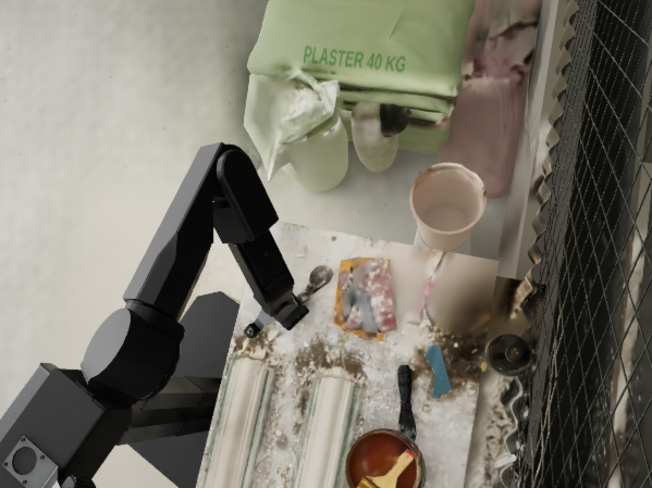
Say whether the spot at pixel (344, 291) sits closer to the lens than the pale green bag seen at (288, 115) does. yes
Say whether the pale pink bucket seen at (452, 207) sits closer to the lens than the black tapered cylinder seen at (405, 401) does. no
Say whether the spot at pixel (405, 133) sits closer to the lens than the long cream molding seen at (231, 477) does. no
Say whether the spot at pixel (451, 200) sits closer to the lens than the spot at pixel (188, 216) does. no
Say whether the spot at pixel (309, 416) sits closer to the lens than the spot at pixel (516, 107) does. yes
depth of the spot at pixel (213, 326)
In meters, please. 2.02 meters
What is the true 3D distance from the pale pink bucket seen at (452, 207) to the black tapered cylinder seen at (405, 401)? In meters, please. 0.84 meters
